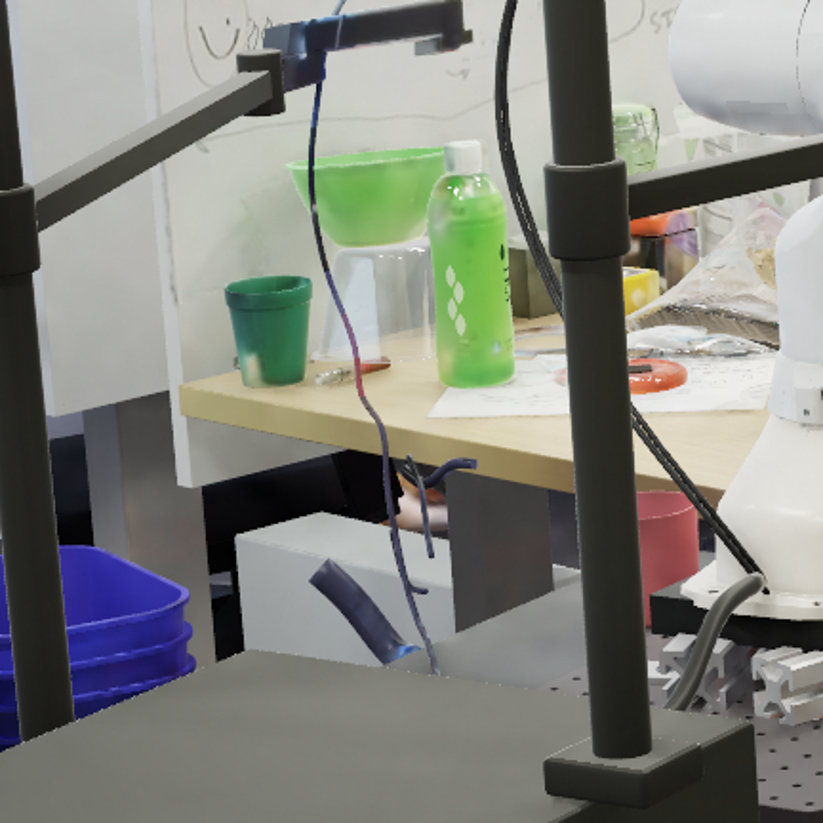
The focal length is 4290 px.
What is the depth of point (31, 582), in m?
2.525
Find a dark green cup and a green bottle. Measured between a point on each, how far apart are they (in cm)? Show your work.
Dark green cup: pixel (265, 341), depth ≈ 371.7 cm
Green bottle: pixel (458, 279), depth ≈ 365.9 cm
Gap in the image plane ≈ 17.8 cm
Depth gap = 371.7 - 365.9 = 5.8 cm
Total distance = √(gap in the image plane² + depth gap²) = √(17.8² + 5.8²) = 18.7 cm
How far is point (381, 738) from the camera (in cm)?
245.1
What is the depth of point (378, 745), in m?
2.437
